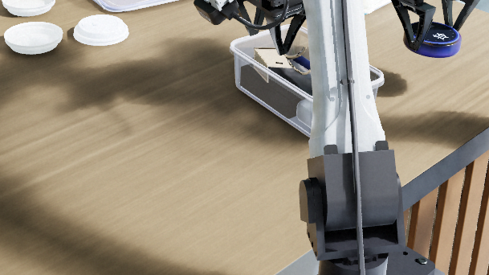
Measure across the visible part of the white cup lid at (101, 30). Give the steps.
True size ≈ 7.9 cm
Edges: (74, 30), (127, 30)
Apparent size = 127 - 74 = 53 px
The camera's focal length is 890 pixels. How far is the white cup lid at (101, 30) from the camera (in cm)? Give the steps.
Depth = focal length * true size / apparent size = 890 * 7.9 / 53 = 132.7 cm
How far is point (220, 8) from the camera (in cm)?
109.6
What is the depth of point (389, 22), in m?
1.48
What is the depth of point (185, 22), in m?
1.42
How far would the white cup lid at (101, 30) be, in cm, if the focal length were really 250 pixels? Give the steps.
Depth = focal length * true size / apparent size = 250 * 7.9 / 53 = 37.3 cm
